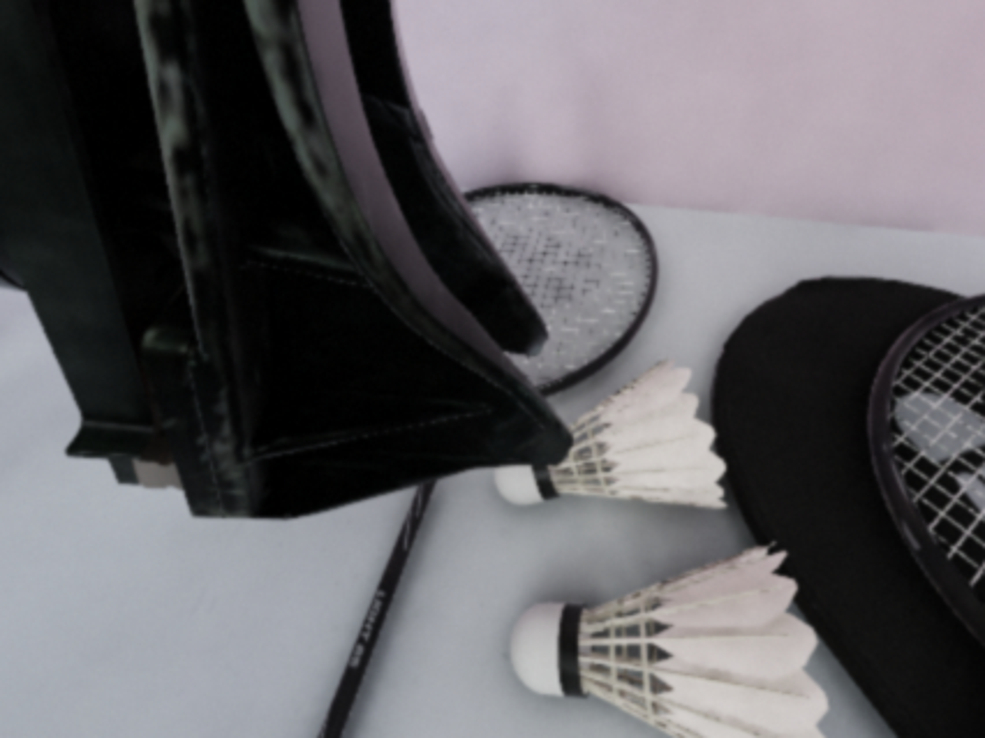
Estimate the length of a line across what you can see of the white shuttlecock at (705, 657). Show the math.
Real size: about 6.0 cm
Edge pixels: (671, 735), (753, 548)
Size in the image = sqrt((753 - 671)^2 + (735 - 548)^2) = 204 px
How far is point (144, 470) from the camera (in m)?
0.080
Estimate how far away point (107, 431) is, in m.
0.078
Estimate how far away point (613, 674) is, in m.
0.129
